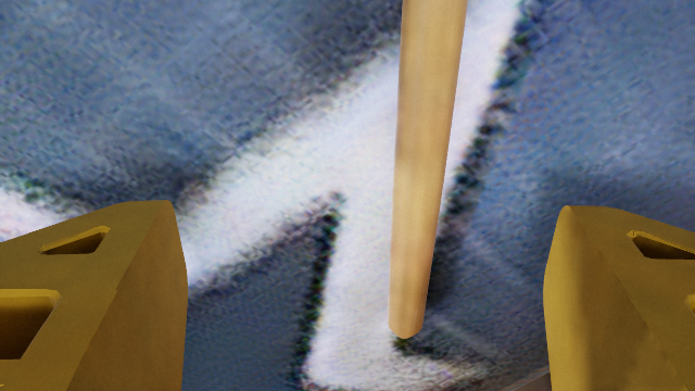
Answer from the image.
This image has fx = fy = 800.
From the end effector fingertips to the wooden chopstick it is 1.9 cm.
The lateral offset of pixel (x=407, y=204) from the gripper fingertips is 0.5 cm right.
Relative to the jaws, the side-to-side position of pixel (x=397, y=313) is 0.5 cm right.
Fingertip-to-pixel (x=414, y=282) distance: 1.6 cm.
